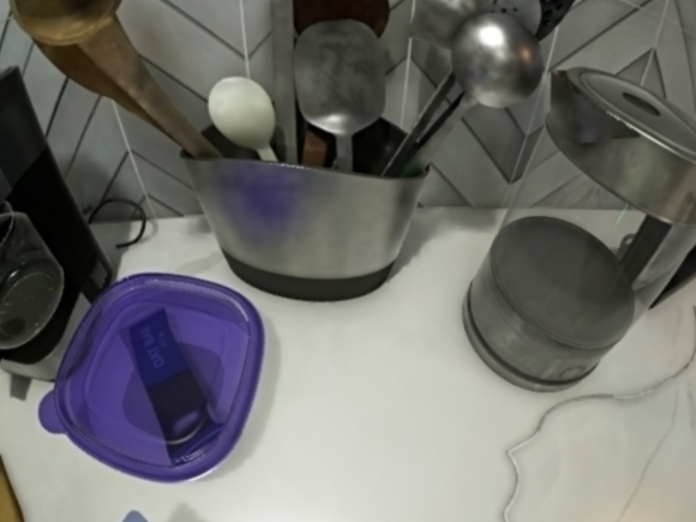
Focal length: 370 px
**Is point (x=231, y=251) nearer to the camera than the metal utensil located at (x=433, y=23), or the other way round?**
metal utensil located at (x=433, y=23)

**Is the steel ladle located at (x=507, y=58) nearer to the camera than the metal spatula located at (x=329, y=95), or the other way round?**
steel ladle

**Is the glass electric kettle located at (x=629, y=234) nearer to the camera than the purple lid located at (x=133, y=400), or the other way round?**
glass electric kettle

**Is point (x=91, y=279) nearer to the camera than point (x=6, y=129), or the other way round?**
point (x=6, y=129)

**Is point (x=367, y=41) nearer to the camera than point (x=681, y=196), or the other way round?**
point (x=681, y=196)

